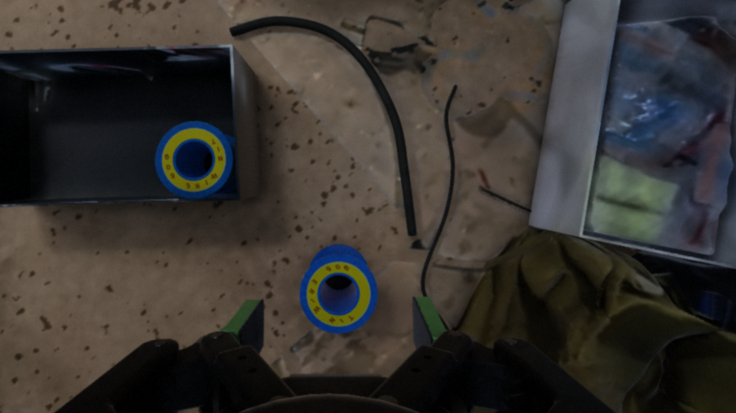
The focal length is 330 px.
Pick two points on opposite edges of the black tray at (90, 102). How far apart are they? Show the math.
True size ≈ 10.0 cm
Opposite edges: (100, 48), (104, 204)
Size in pixels = √((104 - 100)² + (204 - 48)²) = 156 px
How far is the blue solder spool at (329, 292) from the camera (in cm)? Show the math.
True size ≈ 5.0 cm
Opposite edges: (301, 307), (371, 272)
Size in pixels = √((371 - 301)² + (307 - 272)²) = 78 px
Depth = focal length · true size / size in pixels = 330 · 5.0 / 78 = 21.2 cm
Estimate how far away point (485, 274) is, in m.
0.25
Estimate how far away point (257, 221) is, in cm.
25.8
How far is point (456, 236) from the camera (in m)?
0.26
